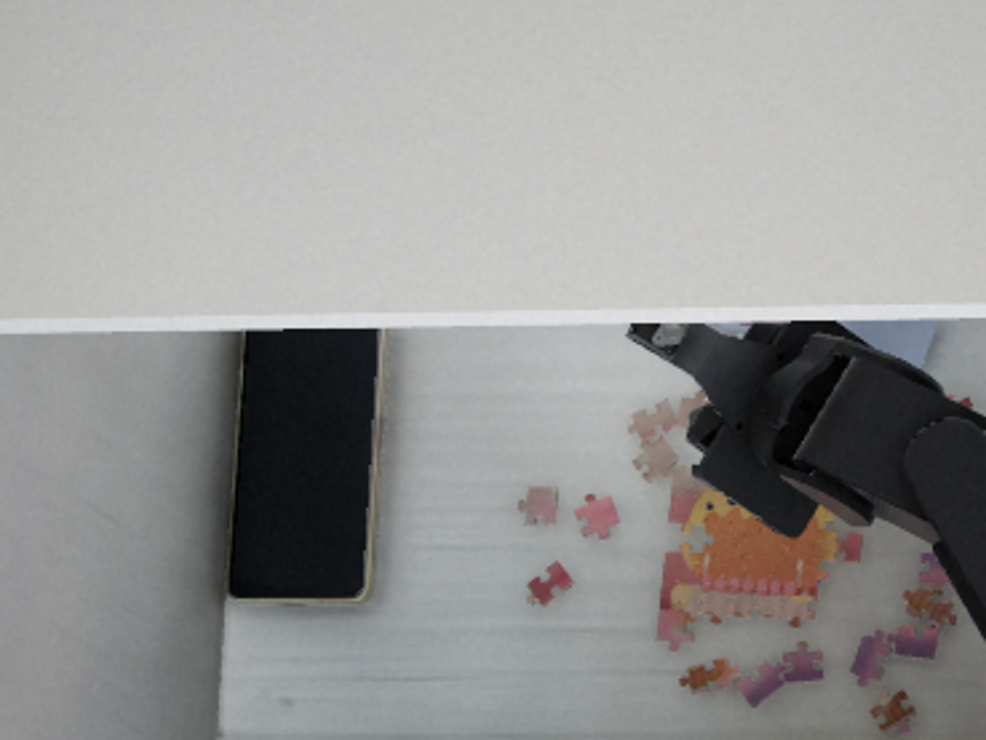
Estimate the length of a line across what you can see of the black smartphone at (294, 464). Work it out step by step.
Actual size ≈ 8.0 cm
Opposite edges: (235, 460), (381, 470)
Size in pixels = sqrt((381 - 235)^2 + (470 - 460)^2) = 146 px
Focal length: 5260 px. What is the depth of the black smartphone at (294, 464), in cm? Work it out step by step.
Distance = focal length * actual size / size in pixels = 5260 * 8.0 / 146 = 288.2 cm
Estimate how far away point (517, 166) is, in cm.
184.0
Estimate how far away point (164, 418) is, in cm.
263.9
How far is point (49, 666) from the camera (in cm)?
248.0
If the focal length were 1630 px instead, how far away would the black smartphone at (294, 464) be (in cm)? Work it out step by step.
Distance = focal length * actual size / size in pixels = 1630 * 8.0 / 146 = 89.3 cm
